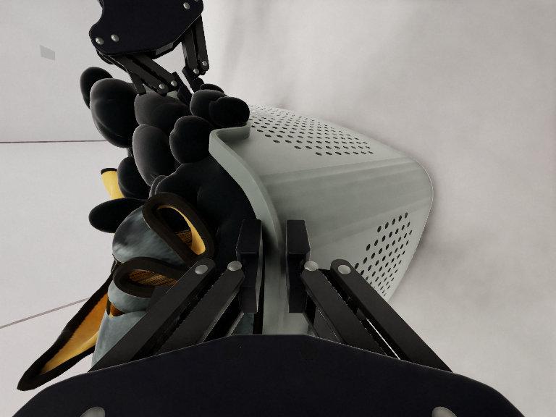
Measured from the camera, pixel column 198, row 144 is 149 mm away.
Of pixel column 170, row 315 and pixel column 400, row 289, the one with the larger depth is pixel column 400, row 289.
From the lens, pixel column 88, row 223 is about 484 mm away.
Pixel column 464, row 266 is at a depth of 215 mm.
From the viewpoint of this photo, pixel column 66, row 7 is 443 mm away.
Seen from the camera, pixel column 316, row 17 lies at a depth of 286 mm.
